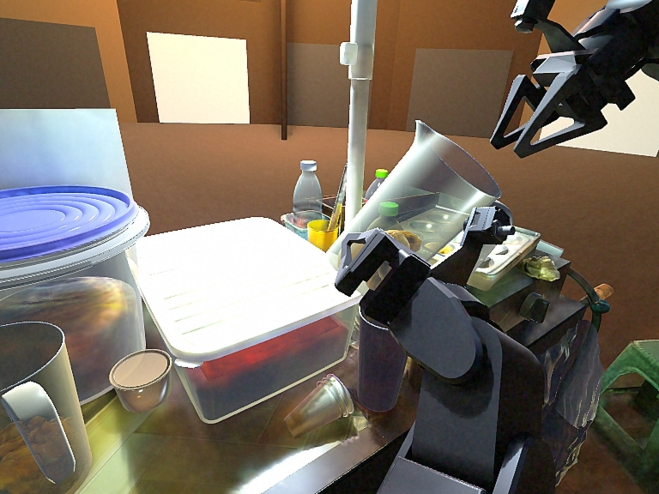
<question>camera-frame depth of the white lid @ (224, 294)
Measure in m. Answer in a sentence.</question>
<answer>The z-distance from the camera to the white lid @ (224, 294) is 0.517 metres.</answer>
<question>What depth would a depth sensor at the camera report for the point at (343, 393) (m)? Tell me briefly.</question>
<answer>The point at (343, 393) sits 0.468 metres from the camera.</answer>
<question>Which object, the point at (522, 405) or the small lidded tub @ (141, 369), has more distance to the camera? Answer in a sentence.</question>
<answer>Given the point at (522, 405) and the small lidded tub @ (141, 369), the farther one from the lens is the small lidded tub @ (141, 369).</answer>
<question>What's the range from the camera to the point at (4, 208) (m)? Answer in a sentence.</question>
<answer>In this image, the depth of the point at (4, 208) is roughly 0.490 metres.</answer>
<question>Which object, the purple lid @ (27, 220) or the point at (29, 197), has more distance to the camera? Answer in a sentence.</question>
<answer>Comparing how far the purple lid @ (27, 220) and the point at (29, 197) are from the camera, the farther is the point at (29, 197).</answer>
